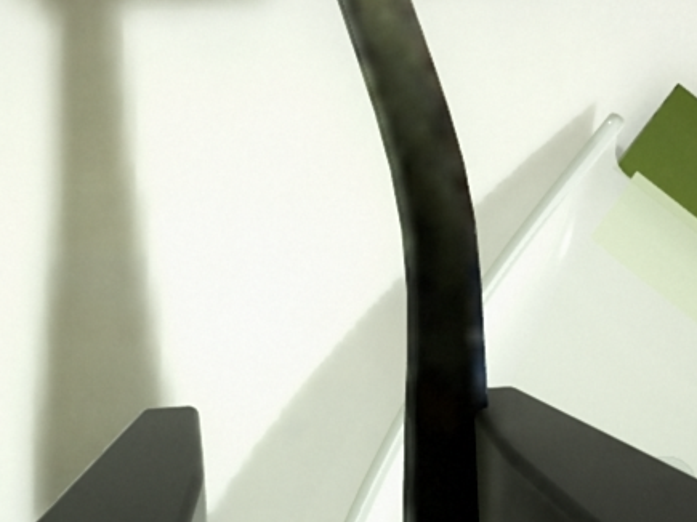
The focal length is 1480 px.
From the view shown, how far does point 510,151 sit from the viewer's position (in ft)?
0.608

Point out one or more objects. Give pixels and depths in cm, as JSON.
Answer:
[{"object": "metal spoon", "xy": [382, 23], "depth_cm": 10.1}]

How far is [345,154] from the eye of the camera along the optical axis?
18.3 centimetres

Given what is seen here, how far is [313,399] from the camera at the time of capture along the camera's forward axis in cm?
18.2

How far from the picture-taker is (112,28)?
179 millimetres

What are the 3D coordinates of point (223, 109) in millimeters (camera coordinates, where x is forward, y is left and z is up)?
(181, 15, 19)

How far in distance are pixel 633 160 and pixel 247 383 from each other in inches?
2.13

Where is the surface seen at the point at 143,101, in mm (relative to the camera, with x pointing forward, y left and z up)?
(180, 25, 20)

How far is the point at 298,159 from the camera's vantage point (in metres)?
0.182

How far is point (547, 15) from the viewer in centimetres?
18.6

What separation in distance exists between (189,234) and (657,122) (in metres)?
0.059

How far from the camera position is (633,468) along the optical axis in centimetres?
9.0

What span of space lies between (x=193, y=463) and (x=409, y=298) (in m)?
0.020

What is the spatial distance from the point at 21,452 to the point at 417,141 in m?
0.094

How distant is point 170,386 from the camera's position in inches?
7.07
